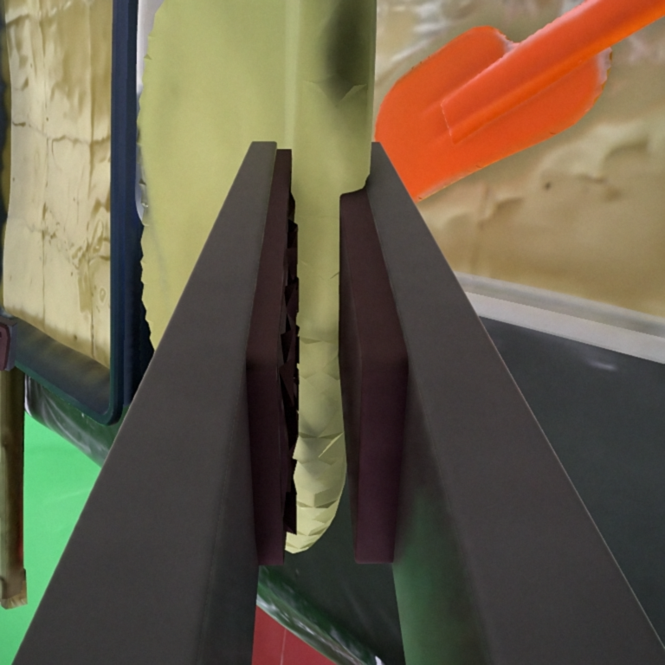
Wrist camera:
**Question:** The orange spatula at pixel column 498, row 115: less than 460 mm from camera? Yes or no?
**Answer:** Yes

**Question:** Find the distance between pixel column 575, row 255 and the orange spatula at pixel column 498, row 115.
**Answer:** About 49 mm

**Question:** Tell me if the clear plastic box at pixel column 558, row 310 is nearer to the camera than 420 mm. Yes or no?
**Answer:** Yes

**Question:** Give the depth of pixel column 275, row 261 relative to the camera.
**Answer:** About 56 mm

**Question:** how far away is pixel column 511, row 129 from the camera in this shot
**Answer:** About 203 mm

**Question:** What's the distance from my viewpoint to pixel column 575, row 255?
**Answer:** About 203 mm

